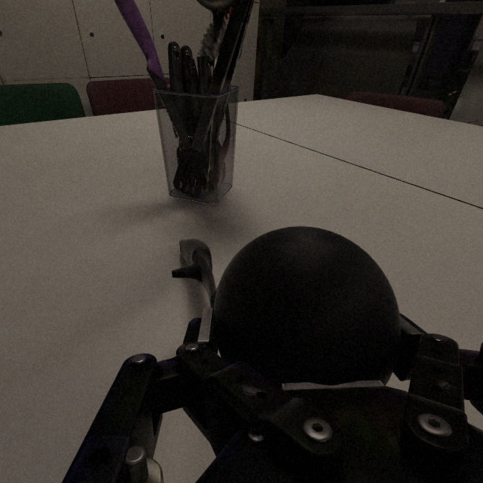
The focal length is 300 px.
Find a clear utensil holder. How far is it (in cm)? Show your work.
Location: (201, 120)
Edges: (194, 200), (195, 93)
Span in the image = √((195 - 194)² + (200 - 93)²) = 107 px
True span ≈ 16.1 cm
Depth = focal length × true span / span in the image = 300 × 16.1 / 107 = 45.1 cm
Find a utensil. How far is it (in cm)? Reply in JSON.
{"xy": [131, 8], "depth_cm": 39.6}
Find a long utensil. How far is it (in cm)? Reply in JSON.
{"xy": [228, 59], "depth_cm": 38.5}
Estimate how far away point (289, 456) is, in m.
0.07
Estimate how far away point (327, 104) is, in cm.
128.6
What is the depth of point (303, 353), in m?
0.10
